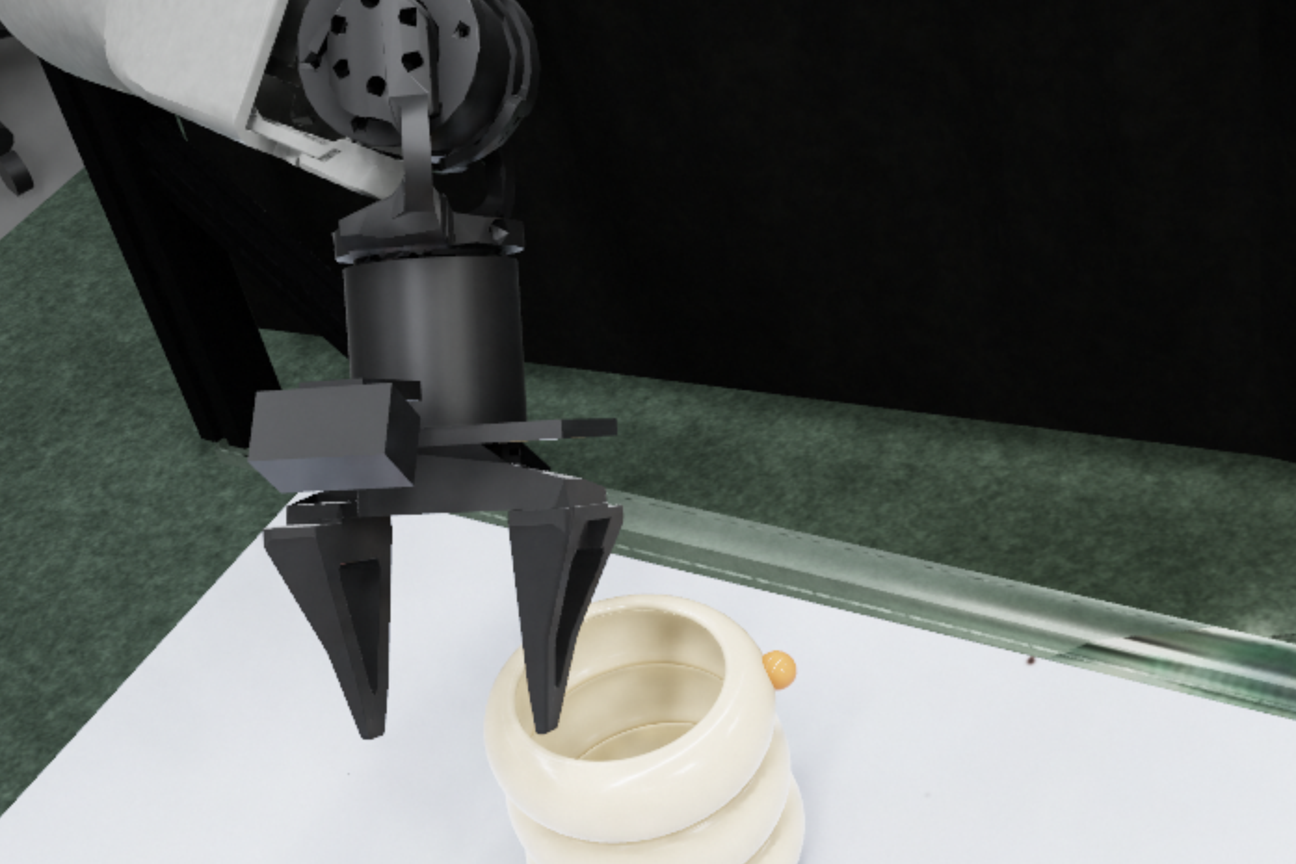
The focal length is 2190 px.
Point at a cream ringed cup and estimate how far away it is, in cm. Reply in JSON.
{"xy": [670, 788], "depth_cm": 73.3}
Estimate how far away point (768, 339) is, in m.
1.997
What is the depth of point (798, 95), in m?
1.797
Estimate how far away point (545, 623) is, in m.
0.692
